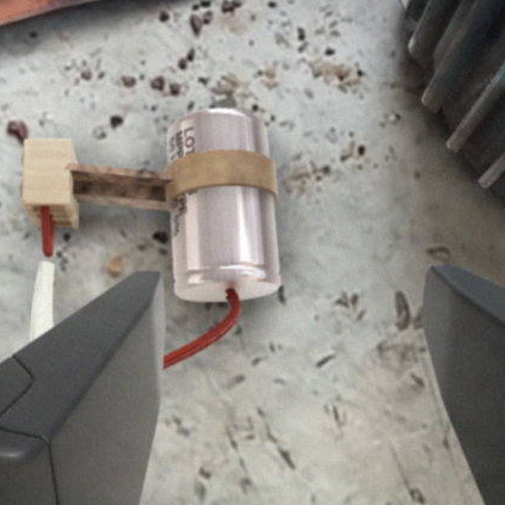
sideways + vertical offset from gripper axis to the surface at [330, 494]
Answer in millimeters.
Right by 15 mm; down by 89 mm
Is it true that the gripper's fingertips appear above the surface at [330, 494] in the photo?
Yes
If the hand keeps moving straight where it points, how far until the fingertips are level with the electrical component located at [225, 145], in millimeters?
86 mm
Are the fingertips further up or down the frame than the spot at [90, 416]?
Up
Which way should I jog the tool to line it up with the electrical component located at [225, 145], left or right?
Left
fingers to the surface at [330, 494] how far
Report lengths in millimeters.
104 mm
